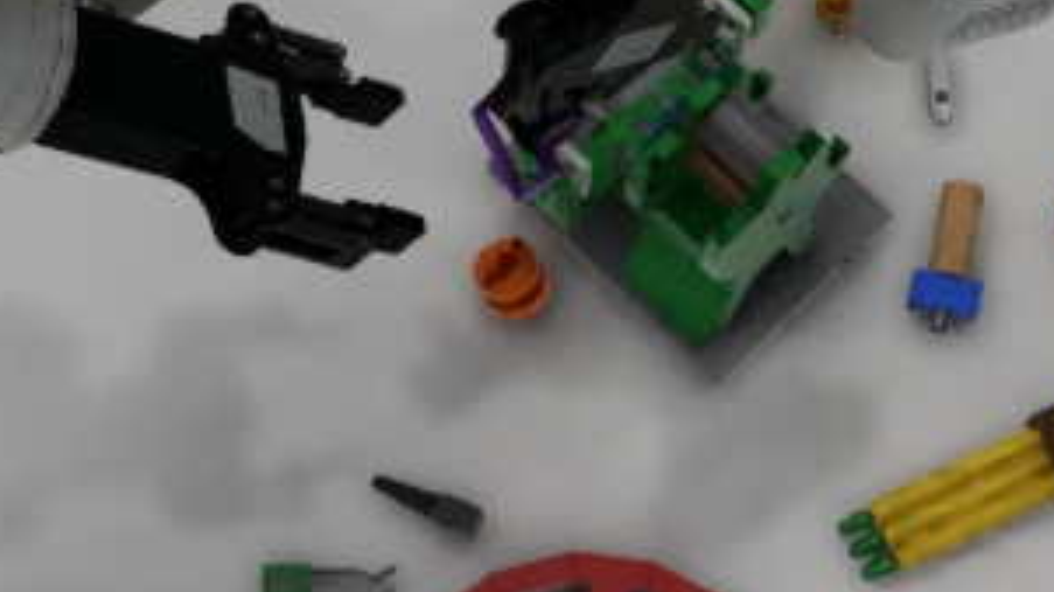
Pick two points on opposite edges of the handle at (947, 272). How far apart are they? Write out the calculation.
Physical span ~ 6.7 cm
Endpoints: (938, 331), (963, 182)
Span in the image = sqrt((963 - 938)**2 + (331 - 182)**2) = 151 px
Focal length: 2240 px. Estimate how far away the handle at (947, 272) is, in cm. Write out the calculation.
Depth = focal length * physical span / span in the image = 2240 * 6.7 / 151 = 99.4 cm
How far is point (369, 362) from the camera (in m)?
0.966
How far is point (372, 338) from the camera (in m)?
0.971
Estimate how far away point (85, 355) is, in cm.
96.3
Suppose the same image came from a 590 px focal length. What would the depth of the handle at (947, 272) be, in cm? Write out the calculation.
Depth = focal length * physical span / span in the image = 590 * 6.7 / 151 = 26.2 cm
